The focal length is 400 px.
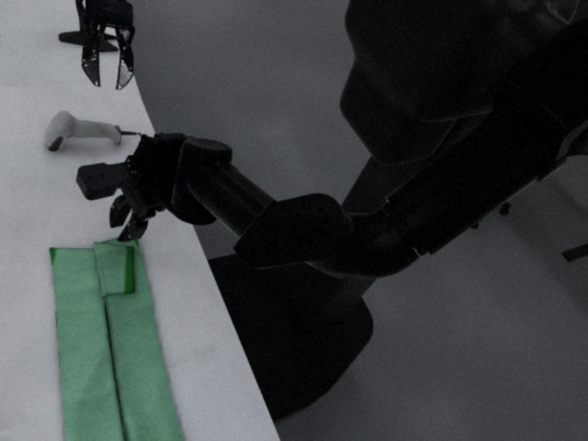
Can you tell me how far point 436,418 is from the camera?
163.9 centimetres

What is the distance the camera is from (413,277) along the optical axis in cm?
209.9

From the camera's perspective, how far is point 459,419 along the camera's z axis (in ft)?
5.474

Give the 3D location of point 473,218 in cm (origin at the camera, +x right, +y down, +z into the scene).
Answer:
(19.0, -0.2, 42.2)

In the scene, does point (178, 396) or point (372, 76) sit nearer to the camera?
point (372, 76)

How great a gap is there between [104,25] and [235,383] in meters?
0.727

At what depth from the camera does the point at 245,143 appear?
234.9 cm

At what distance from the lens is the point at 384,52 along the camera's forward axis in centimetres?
55.7

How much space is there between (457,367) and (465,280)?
0.548 m

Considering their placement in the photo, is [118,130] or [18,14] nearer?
[118,130]

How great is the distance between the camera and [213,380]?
2.399 ft

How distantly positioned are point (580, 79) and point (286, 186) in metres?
1.895

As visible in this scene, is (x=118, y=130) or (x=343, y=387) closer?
(x=118, y=130)

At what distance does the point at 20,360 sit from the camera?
656mm

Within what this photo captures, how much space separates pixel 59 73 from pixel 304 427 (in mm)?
1423

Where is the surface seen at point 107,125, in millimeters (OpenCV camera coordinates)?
(-450, -230, 966)

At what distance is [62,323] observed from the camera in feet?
2.304
